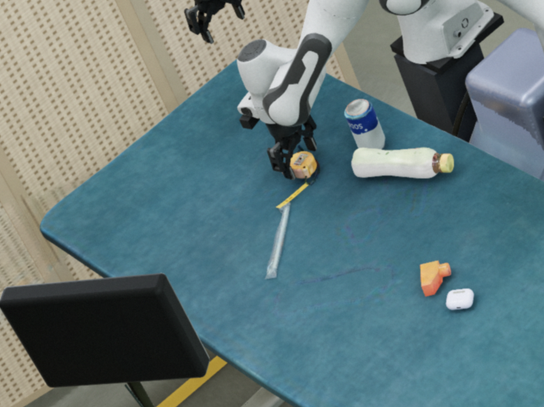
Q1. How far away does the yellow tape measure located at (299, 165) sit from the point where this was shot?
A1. about 4.47 m

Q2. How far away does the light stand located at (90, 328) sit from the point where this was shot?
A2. about 2.93 m

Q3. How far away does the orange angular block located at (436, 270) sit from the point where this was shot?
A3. about 4.09 m

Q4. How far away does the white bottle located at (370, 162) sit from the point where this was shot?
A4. about 4.37 m

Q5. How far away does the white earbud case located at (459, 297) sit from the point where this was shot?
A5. about 4.03 m

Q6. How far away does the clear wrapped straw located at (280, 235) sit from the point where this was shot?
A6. about 4.36 m

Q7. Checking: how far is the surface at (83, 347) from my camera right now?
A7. about 2.97 m

